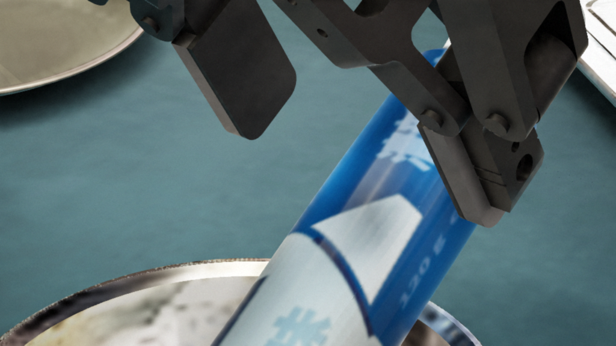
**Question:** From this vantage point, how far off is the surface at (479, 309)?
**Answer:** 486 millimeters

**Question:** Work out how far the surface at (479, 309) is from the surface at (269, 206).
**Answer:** 88 millimeters

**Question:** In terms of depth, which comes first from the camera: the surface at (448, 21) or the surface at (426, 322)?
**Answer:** the surface at (448, 21)

